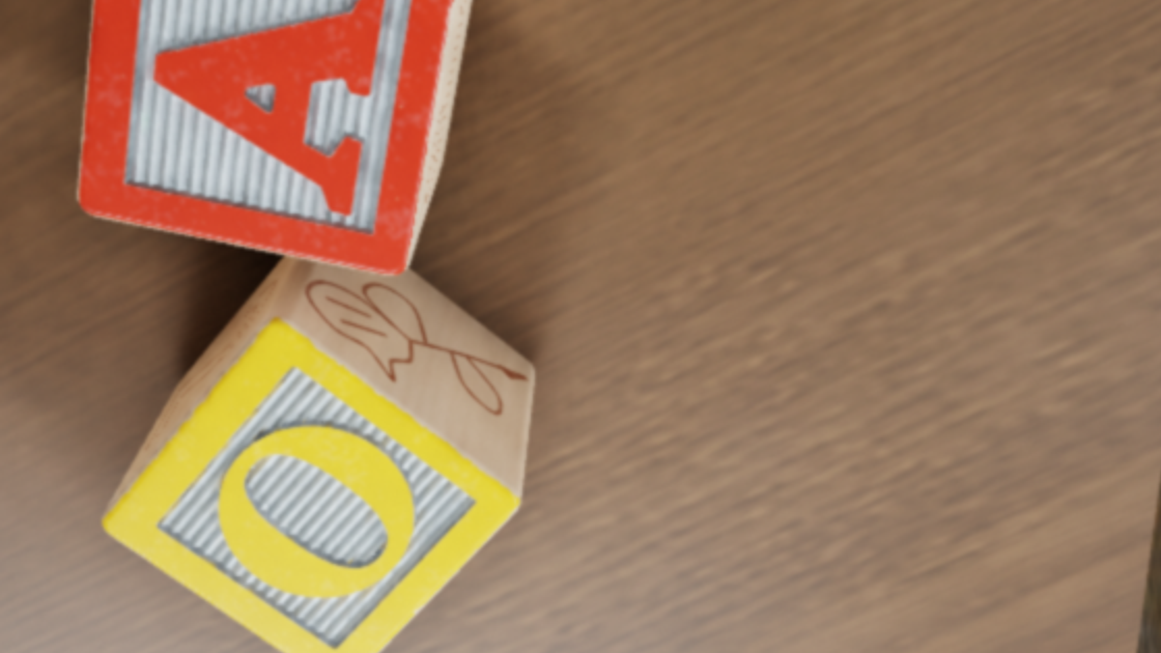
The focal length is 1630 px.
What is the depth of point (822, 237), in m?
0.174
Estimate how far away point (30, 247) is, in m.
0.176
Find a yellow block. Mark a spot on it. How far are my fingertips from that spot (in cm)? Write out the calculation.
Where the fingertips would meet: at (486, 629), depth ≈ 7.5 cm
Yellow block: at (361, 461), depth ≈ 15.3 cm
Forward = object depth - fingertip depth = 15.3 - 7.5 = 7.8 cm
Right of the fingertips ≈ -1.6 cm
Down from the fingertips ≈ -0.4 cm
Total distance = √(forward² + right² + down²) = √(7.8² + (-1.6)² + (-0.4)²) = 8.0 cm
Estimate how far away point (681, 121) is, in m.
0.169
